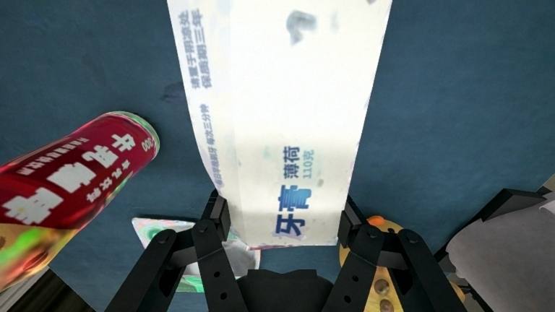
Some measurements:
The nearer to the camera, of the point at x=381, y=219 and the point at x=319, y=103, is the point at x=319, y=103.
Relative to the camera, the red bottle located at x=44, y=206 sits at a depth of 4 inches.
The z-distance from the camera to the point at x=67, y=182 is 4 inches.
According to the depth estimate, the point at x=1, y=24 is 6 inches from the camera.
